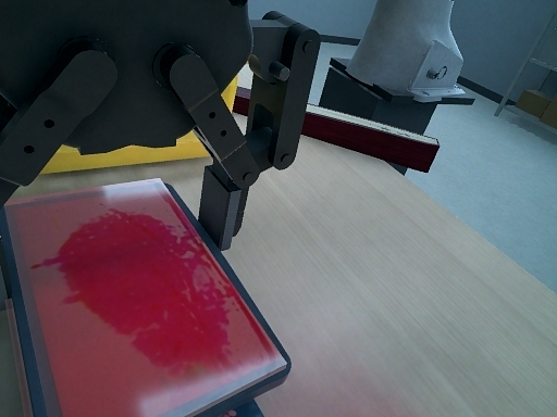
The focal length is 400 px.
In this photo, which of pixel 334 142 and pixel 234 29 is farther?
pixel 334 142

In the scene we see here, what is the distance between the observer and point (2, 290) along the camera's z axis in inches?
5.28

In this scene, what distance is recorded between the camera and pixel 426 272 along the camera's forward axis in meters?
0.284

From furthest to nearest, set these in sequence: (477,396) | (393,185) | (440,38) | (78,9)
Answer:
(440,38) > (393,185) > (477,396) > (78,9)

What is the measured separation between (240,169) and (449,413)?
157 mm

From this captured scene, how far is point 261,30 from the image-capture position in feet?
0.457

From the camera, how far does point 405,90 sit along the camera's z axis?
625 mm

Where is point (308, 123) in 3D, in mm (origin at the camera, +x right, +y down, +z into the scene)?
(32, -91, 424)

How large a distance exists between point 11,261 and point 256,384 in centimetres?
10.1

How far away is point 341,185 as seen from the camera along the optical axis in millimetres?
359

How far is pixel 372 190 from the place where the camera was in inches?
14.33

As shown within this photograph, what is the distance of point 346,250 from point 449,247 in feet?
0.307

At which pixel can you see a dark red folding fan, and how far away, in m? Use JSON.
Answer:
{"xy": [400, 149], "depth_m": 0.416}

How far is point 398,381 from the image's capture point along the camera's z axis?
204mm

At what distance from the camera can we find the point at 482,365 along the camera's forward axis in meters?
0.225

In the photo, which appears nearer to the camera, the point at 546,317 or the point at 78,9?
the point at 78,9

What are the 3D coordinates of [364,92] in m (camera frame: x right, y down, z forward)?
(0.138, -0.185, 0.635)

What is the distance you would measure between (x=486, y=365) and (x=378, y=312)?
0.065m
